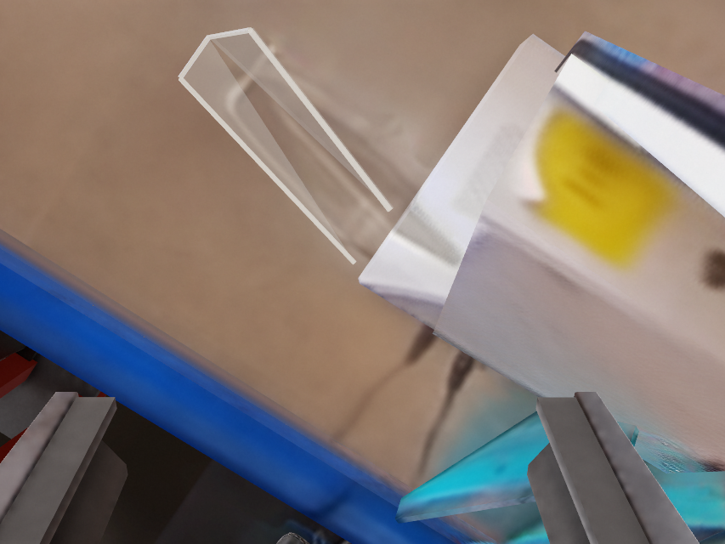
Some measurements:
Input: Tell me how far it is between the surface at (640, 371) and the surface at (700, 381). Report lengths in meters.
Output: 0.024 m
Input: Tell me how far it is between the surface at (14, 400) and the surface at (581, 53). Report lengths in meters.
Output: 1.104 m
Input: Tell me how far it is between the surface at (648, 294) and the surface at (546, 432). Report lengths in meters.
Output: 0.112 m
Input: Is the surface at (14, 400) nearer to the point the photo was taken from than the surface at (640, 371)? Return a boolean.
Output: false
